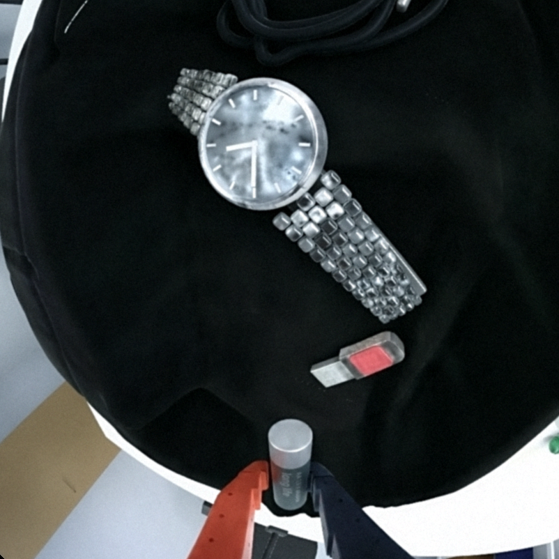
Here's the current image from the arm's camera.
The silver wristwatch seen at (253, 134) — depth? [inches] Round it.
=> 3
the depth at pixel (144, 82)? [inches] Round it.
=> 3
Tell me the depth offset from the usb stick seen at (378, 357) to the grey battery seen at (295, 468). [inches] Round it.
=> -1
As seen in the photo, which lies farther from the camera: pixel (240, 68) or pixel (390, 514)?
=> pixel (390, 514)
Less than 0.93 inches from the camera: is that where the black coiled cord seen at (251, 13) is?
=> nope
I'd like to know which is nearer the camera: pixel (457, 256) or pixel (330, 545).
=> pixel (330, 545)
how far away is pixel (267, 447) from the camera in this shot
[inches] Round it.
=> 6
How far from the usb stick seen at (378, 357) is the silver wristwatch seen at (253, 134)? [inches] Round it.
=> 4
